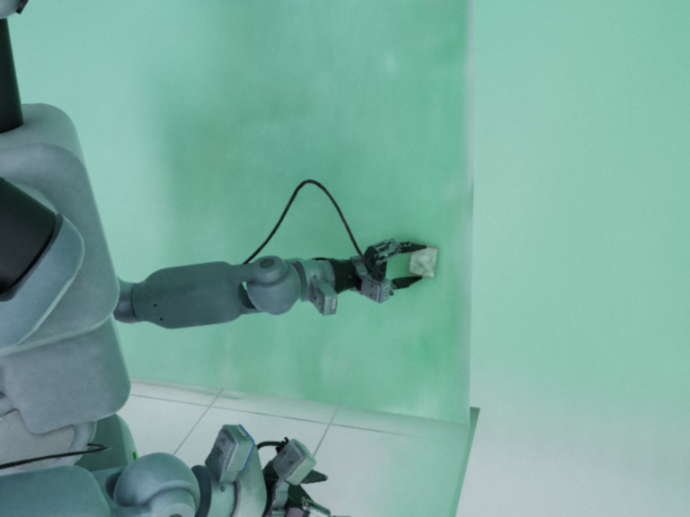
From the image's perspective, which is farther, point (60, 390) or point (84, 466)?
point (84, 466)

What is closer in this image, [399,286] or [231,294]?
[231,294]

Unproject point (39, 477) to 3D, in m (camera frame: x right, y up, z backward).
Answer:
(-0.324, -0.233, -0.720)

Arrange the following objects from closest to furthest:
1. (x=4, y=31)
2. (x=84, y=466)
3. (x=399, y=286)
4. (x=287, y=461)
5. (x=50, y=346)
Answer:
(x=4, y=31) → (x=50, y=346) → (x=287, y=461) → (x=84, y=466) → (x=399, y=286)

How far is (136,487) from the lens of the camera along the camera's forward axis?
0.75 meters

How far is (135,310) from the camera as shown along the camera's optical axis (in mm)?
1189

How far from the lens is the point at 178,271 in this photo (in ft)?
3.91

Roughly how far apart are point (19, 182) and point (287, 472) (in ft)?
1.54

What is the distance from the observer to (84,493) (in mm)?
714

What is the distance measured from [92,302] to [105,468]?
0.40 metres

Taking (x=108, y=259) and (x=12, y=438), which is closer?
(x=108, y=259)

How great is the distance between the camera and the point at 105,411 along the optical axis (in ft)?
2.91

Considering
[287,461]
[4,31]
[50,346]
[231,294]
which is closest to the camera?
[4,31]

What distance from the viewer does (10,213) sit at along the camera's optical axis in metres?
0.61

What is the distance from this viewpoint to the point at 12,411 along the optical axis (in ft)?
2.75

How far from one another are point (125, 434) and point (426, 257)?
0.63m

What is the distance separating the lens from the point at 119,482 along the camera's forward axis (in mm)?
771

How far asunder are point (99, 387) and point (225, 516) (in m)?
0.23

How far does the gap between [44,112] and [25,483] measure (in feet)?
1.47

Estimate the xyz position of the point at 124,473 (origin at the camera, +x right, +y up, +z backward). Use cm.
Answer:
(-25.2, -24.6, -77.4)

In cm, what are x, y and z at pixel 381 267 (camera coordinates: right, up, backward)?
(6.7, -1.7, -125.5)

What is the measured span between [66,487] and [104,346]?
0.19 metres

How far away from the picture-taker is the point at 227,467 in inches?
31.76
